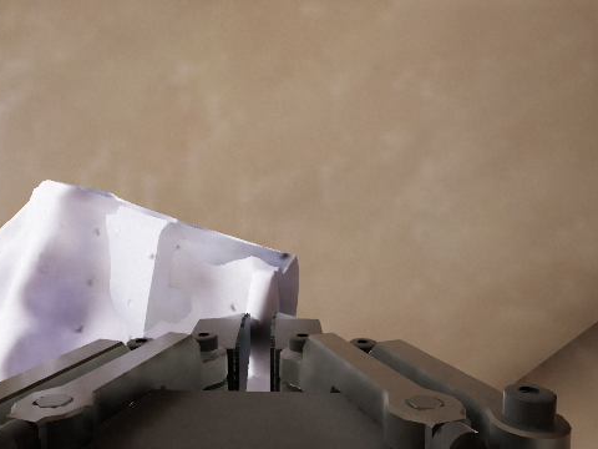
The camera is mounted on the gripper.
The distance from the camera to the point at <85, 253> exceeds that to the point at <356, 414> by 127 millimetres.
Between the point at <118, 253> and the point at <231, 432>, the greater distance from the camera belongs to the point at <118, 253>.
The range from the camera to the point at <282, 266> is 188 millimetres.
